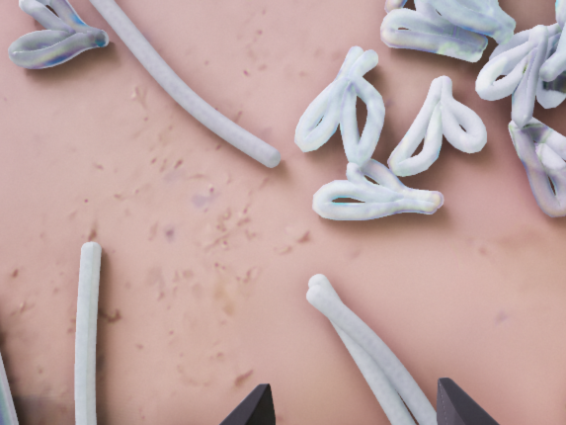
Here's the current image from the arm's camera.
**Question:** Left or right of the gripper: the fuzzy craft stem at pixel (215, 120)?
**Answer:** Left!

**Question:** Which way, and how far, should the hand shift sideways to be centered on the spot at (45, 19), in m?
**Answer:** 0.117 meters to the left.

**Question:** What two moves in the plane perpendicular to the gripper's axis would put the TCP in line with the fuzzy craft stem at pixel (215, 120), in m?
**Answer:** Go 0.050 meters to the left and 0.063 meters up.

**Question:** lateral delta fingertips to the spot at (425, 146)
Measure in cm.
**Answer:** Roughly 2.6 centimeters to the right.

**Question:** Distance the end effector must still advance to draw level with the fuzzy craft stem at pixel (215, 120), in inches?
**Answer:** 2.8 inches ahead.

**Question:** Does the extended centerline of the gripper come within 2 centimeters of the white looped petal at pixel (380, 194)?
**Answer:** no

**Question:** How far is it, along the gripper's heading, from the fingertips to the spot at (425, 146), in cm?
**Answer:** Approx. 6.6 centimeters.

